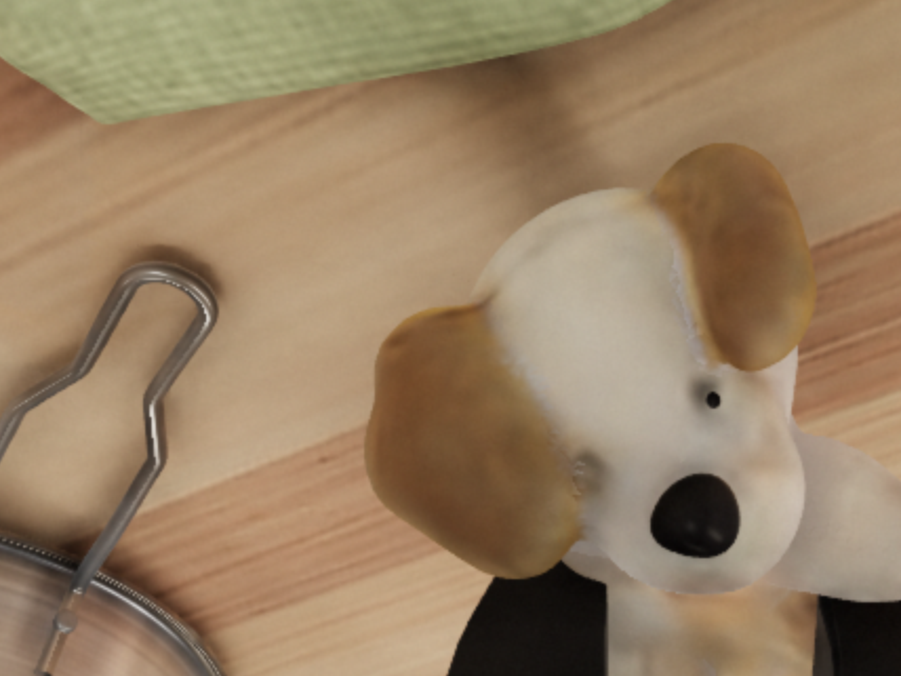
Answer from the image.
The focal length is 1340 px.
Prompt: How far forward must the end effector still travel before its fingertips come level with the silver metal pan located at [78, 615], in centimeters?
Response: 3.3

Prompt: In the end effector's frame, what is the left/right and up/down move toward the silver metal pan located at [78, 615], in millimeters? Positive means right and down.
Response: [-93, 28]

